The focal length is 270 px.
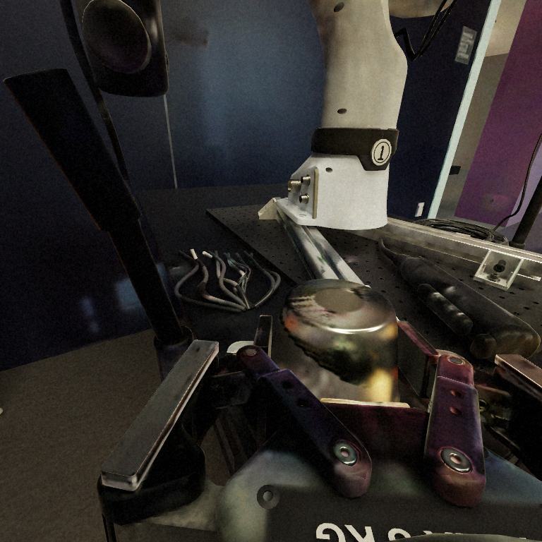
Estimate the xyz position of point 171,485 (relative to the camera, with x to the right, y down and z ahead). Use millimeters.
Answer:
(-23, 49, 63)

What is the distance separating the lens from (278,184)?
1105 mm

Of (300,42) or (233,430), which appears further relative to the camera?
(300,42)

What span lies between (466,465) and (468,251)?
431 millimetres

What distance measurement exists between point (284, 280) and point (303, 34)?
1.397 meters

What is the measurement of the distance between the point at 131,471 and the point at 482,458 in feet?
0.266

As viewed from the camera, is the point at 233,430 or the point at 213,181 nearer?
the point at 233,430

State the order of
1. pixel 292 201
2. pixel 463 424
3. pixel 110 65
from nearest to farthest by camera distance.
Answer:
pixel 463 424 < pixel 110 65 < pixel 292 201

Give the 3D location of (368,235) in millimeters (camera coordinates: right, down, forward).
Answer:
(184, -68, 521)

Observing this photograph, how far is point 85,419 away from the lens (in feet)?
3.187

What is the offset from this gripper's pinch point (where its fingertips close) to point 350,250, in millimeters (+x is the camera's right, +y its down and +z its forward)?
(99, -69, 299)

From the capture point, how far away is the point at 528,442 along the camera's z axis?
0.101 meters

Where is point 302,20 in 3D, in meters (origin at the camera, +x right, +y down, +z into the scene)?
(0.140, -1.116, 1.222)

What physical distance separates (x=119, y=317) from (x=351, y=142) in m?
1.327

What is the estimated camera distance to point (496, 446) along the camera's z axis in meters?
0.189

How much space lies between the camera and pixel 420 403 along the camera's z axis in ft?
0.714

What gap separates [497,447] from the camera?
0.189 meters

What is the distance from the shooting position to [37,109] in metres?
0.121

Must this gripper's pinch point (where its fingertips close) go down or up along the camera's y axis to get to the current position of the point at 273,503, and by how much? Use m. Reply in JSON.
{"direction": "down", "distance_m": 0.017}

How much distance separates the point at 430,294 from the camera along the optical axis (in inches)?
11.36

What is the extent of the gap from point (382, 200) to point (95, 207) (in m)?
0.391

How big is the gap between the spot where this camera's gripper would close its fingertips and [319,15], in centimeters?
39.1

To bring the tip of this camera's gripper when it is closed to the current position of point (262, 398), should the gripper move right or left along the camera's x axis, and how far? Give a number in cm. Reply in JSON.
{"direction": "left", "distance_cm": 3.9}

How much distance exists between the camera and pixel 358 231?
53.3cm

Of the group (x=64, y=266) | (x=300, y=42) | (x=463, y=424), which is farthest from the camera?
(x=300, y=42)

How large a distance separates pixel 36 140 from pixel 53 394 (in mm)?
929
